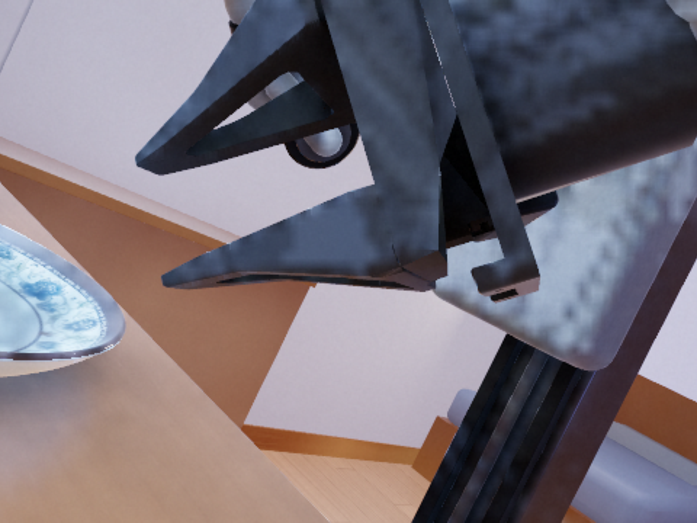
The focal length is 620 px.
How far is point (357, 230) from where the picture was taken? Report lengths in mm.
=> 139 mm.
How far from the camera would you say point (416, 221) is? Report lengths in mm.
=> Roughly 137 mm.
What's the distance to point (680, 128) from the camera position? Report lengths in mm.
=> Around 143 mm.
distance from camera to point (196, 272)? Report lengths in mm.
=> I'd say 172 mm.
Point (588, 375) is how far from point (549, 513)? Report lengths in mm.
=> 155 mm
Identify whichever of point (588, 375) and point (122, 485) lies farther from the camera.
=> Point (588, 375) is further away.
How long would a straight line from point (196, 272) to point (122, 485) be? Report lengths in mm.
=> I'd say 61 mm.
